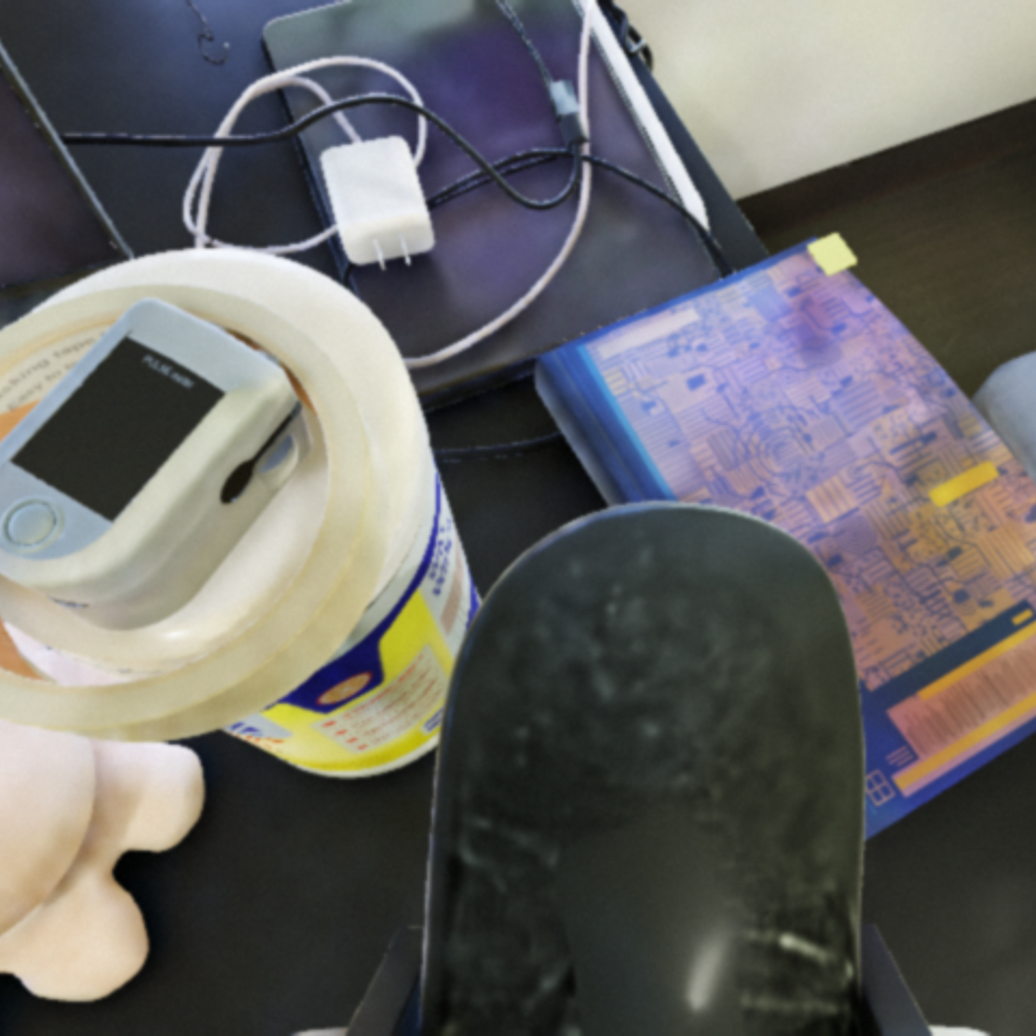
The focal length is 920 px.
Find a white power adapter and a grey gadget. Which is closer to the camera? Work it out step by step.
White power adapter: at (383, 201), depth ≈ 44.3 cm
Grey gadget: at (126, 482), depth ≈ 16.7 cm
Depths: 16.7 < 44.3
Closer: grey gadget
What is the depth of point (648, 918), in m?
0.13
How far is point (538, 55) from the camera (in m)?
0.53
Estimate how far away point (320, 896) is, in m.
0.37
